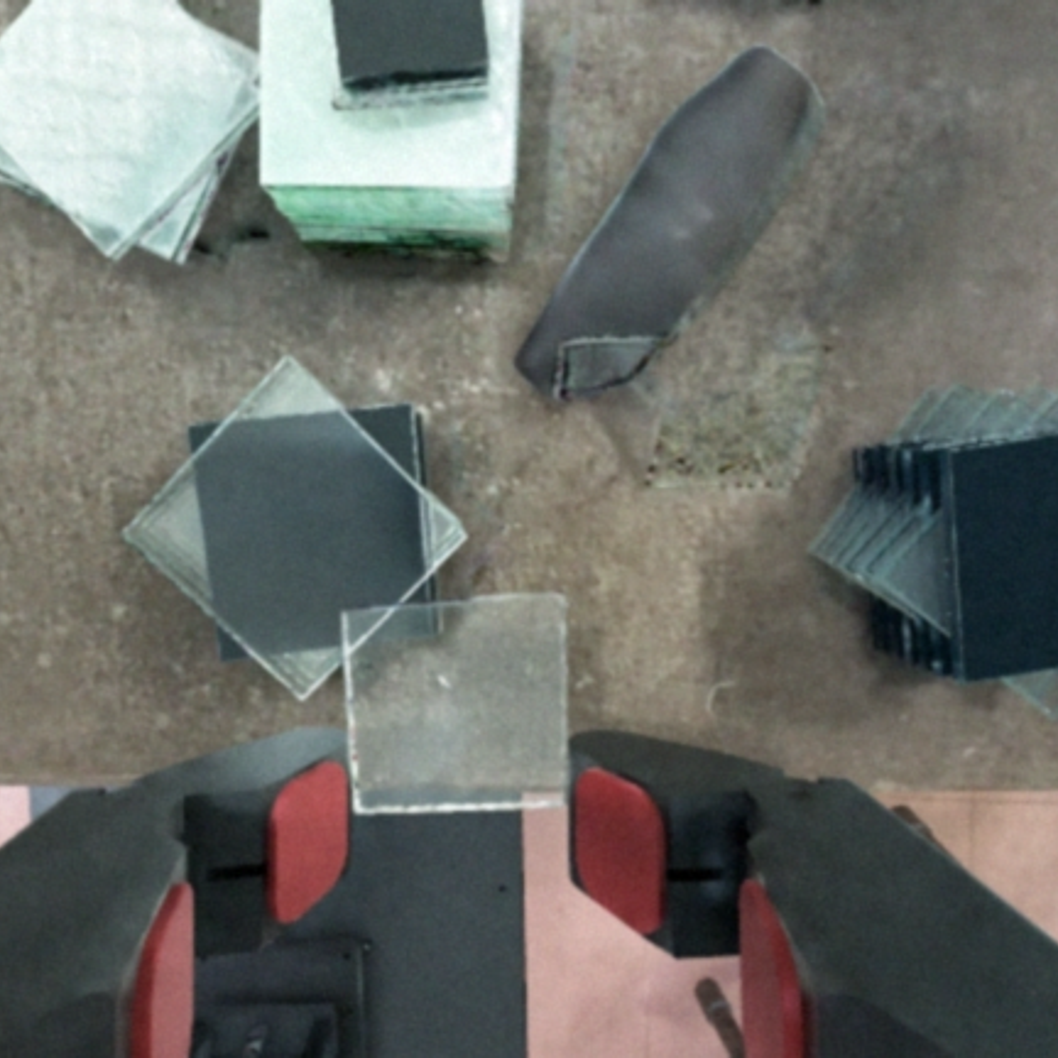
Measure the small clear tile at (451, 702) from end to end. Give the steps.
Actual size ~ 6.4 cm
Endpoints: (345, 707), (565, 698)
Size in pixels = sqrt((565 - 345)**2 + (707 - 698)**2) = 220 px
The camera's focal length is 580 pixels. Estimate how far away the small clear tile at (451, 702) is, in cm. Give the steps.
Depth = focal length * actual size / size in pixels = 580 * 6.4 / 220 = 16.9 cm
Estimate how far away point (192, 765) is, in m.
0.156
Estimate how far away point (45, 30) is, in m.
0.233
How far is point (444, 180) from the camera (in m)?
0.200
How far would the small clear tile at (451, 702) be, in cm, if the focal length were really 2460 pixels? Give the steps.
Depth = focal length * actual size / size in pixels = 2460 * 6.4 / 220 = 71.6 cm
